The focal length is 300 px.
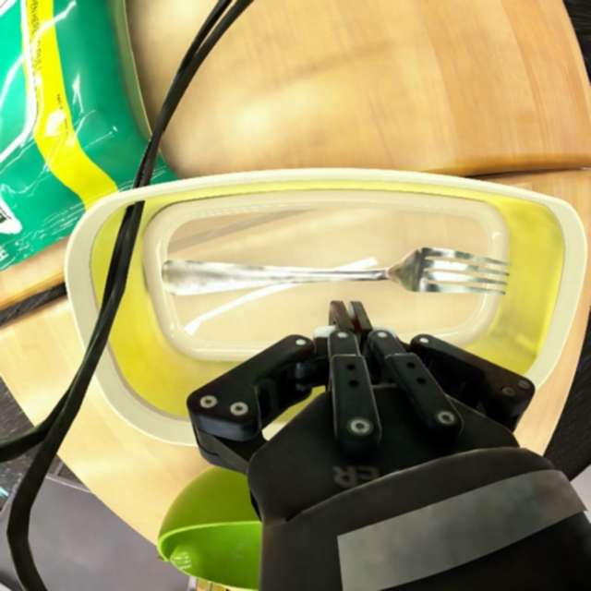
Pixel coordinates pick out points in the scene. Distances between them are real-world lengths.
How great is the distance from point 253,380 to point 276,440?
0.025 m

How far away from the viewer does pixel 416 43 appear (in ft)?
0.389

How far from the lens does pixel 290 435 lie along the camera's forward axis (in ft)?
0.248

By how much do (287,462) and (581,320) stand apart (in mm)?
309

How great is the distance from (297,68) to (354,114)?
40 mm

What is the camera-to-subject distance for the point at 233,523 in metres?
0.118

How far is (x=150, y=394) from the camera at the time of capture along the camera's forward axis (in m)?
0.136

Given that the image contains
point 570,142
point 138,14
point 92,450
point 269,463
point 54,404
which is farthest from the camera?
point 92,450

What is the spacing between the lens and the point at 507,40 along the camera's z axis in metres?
0.111

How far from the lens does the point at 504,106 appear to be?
131 millimetres

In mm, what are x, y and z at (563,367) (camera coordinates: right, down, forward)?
(279, 75, 214)

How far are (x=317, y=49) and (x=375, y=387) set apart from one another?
16.6 centimetres

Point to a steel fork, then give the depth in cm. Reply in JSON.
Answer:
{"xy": [177, 274], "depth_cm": 15.8}

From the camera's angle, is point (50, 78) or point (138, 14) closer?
point (50, 78)

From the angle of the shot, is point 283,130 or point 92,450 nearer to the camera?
point 283,130

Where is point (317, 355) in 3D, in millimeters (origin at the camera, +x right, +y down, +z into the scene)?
(9, 25, 119)

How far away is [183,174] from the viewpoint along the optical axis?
143 millimetres

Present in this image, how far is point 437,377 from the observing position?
0.397 ft
